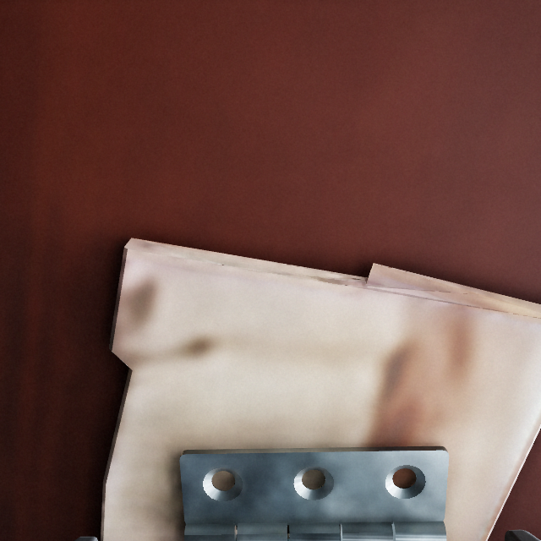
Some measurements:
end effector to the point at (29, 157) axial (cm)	2.2
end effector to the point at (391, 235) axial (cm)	2.1
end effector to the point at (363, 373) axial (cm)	1.4
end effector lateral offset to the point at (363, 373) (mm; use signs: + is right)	+10
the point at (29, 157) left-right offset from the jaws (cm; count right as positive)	-4.4
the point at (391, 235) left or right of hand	right
